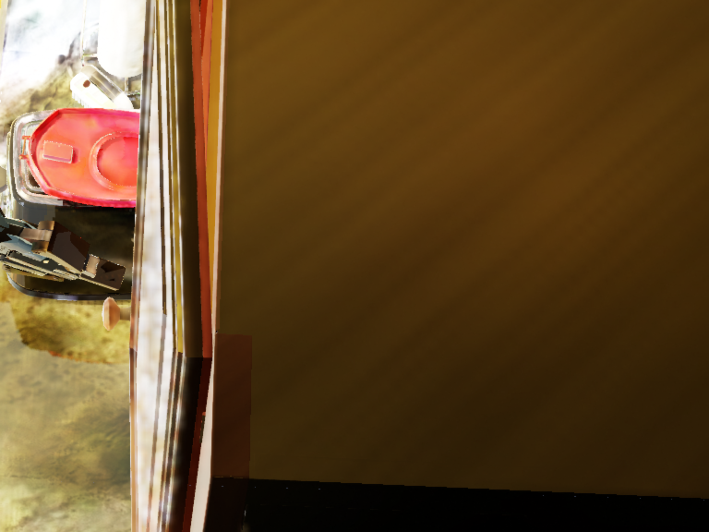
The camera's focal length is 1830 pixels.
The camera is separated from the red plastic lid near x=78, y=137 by two hundred twenty-two centimetres.
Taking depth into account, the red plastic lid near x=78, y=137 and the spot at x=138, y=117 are eight centimetres apart.
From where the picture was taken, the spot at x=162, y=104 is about one hundred three centimetres away.
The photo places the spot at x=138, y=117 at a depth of two hundred twenty-four centimetres.
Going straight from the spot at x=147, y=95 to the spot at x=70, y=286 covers one hundred centimetres.
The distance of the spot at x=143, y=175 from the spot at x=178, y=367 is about fifty-two centimetres.
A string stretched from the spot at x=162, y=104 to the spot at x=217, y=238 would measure fourteen centimetres.
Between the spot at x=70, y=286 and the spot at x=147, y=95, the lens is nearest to the spot at x=147, y=95.
